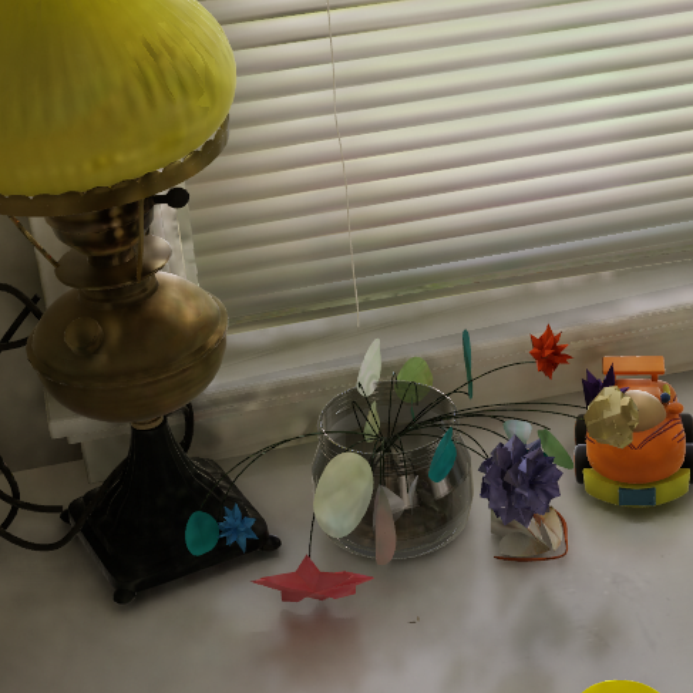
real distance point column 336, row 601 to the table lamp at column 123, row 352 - 227 mm
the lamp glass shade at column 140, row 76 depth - 932 mm
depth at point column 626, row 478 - 1150 mm
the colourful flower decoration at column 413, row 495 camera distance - 1103 mm
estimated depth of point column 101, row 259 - 1053 mm
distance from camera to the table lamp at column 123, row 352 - 1040 mm
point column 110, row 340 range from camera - 1043 mm
